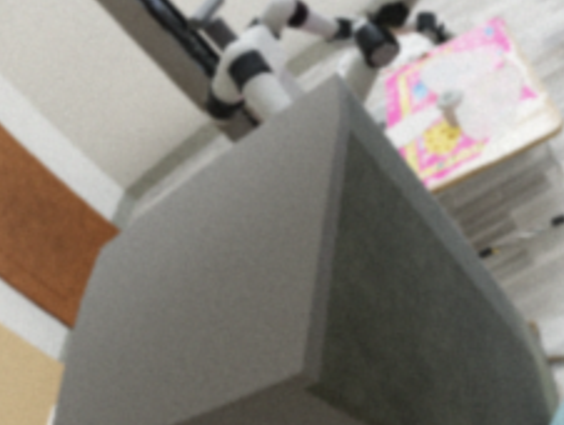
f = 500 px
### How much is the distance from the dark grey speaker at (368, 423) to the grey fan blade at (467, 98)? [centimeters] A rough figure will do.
86 cm

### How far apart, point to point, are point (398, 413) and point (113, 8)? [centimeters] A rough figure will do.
120 cm

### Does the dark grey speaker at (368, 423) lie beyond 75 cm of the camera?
no

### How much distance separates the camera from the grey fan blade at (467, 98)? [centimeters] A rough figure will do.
99 cm

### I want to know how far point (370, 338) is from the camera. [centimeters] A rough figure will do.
33 cm

